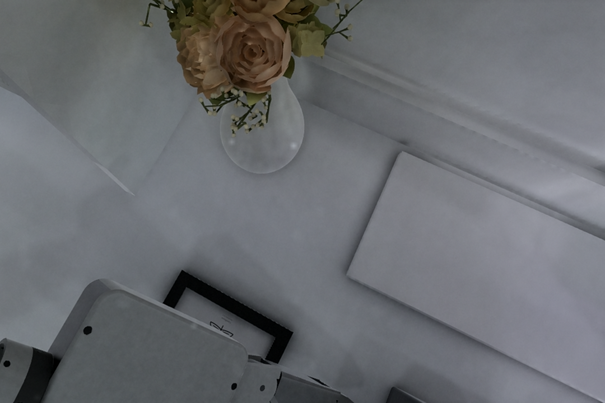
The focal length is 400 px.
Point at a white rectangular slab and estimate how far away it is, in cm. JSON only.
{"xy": [439, 233], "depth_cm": 49.7}
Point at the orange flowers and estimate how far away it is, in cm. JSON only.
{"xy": [249, 29], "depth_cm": 27.3}
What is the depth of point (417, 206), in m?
0.506
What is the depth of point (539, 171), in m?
0.460
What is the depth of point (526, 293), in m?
0.478
